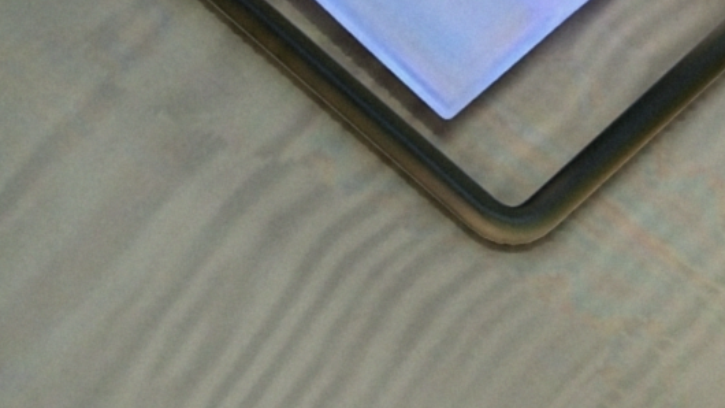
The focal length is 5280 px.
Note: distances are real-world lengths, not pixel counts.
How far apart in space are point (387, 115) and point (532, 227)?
3.1cm

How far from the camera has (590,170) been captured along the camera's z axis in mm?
874

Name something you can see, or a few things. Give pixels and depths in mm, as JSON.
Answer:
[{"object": "black wire storage rack", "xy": [346, 88], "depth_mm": 882}]

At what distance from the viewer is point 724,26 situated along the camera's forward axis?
88.6cm

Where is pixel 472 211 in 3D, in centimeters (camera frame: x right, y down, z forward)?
(1.8, 0.1, 87.2)

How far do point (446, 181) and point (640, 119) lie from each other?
1.35 inches

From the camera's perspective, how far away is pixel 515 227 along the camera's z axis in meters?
0.870

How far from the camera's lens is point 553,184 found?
0.873 meters

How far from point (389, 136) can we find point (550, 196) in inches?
1.14

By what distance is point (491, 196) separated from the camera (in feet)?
2.866

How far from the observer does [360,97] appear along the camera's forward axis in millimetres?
881

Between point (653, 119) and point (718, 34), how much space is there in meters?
0.019

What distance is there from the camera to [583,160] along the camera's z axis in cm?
87.5

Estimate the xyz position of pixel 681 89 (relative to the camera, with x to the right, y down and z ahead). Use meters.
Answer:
(0.053, -0.019, 0.881)

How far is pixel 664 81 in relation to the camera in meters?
0.882
